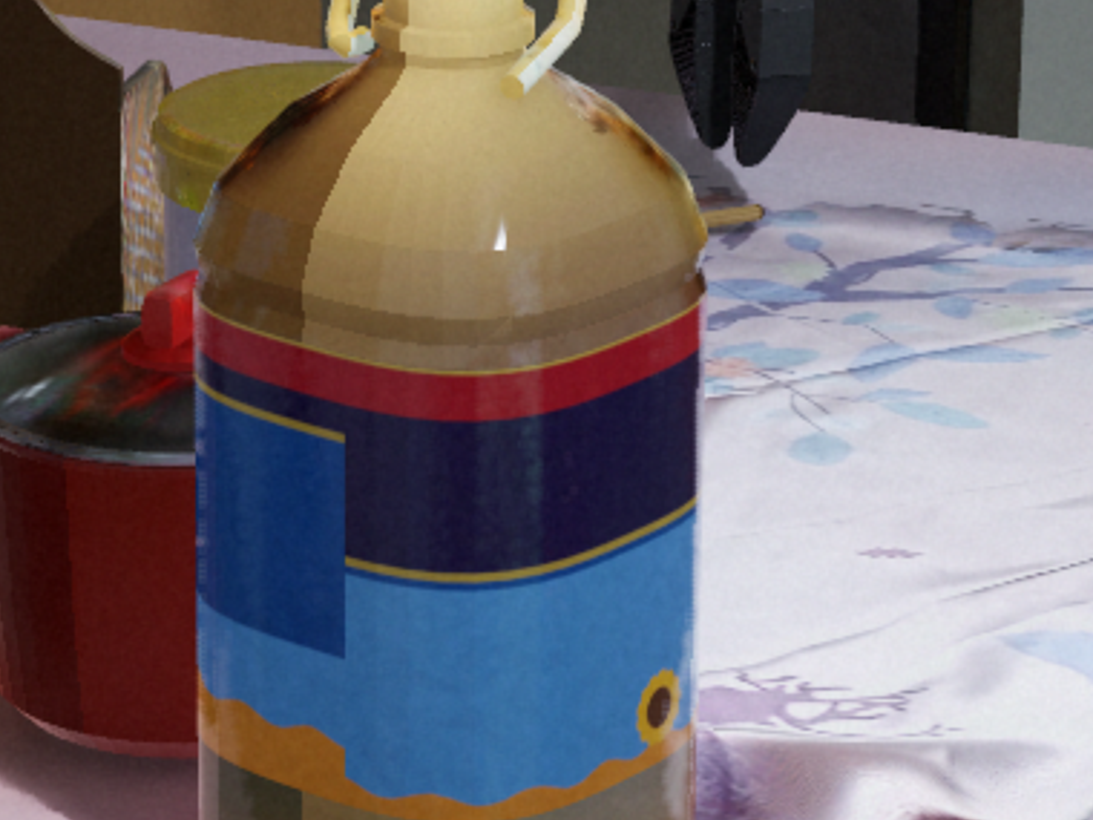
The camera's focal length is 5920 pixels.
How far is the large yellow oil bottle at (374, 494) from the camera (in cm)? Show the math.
True span ≈ 16.7 cm
Opposite edges: (195, 494), (701, 494)
Span in the image = 701 - 195 = 506 px
Depth = focal length * true span / span in the image = 5920 * 16.7 / 506 = 195.4 cm
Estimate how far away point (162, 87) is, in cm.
246.7
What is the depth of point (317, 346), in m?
1.900
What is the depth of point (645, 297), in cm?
192.0
